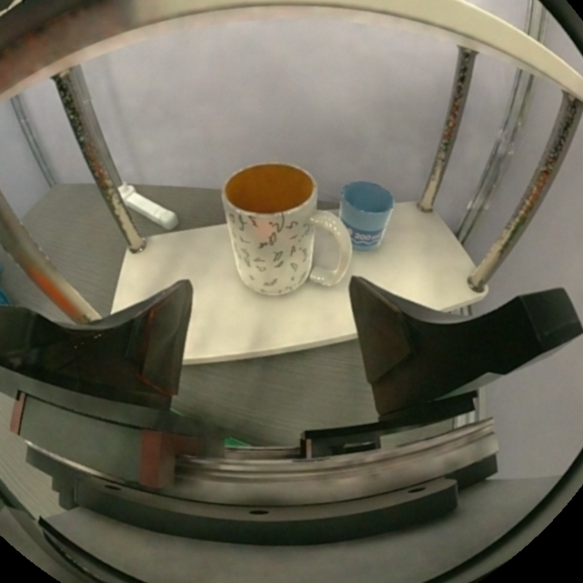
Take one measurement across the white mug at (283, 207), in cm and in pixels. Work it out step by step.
Actual size ≈ 13.5 cm
Edge pixels: (273, 162), (300, 284)
Apparent size = √((300 - 273)² + (284 - 162)²) = 125 px
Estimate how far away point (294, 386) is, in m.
0.293
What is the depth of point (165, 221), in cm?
47.9
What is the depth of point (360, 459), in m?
0.027
